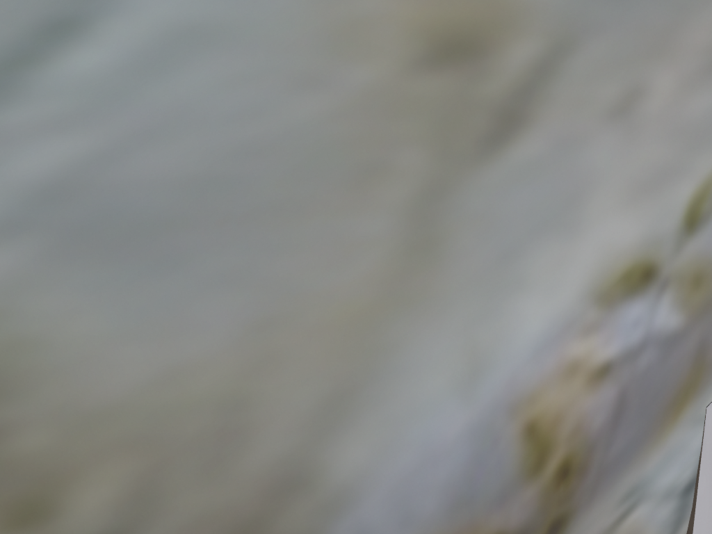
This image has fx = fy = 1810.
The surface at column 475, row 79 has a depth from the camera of 275mm.
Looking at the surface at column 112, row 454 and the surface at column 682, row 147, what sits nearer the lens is the surface at column 112, row 454.
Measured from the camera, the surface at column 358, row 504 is 285mm away.
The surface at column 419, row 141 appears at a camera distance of 270mm.
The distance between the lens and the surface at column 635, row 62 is 302mm.
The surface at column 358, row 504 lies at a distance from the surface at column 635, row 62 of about 87mm.
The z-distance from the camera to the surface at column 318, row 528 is 280mm.
